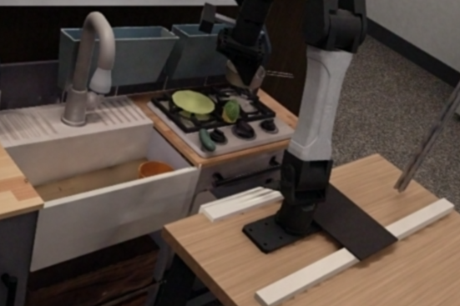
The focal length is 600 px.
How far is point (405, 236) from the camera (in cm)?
120.6
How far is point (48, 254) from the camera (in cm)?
104.8
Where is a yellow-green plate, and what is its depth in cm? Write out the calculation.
Pixel: (204, 106)
Edge pixels: (172, 96), (214, 107)
Apparent size = sqrt((214 - 172)^2 + (107 - 96)^2) = 43 px
Physical size ≈ 9.6 cm
Distance = focal length * physical size / apparent size = 600 * 9.6 / 43 = 134.0 cm
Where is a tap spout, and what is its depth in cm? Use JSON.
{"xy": [103, 29], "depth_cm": 101.3}
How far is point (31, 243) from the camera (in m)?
1.011
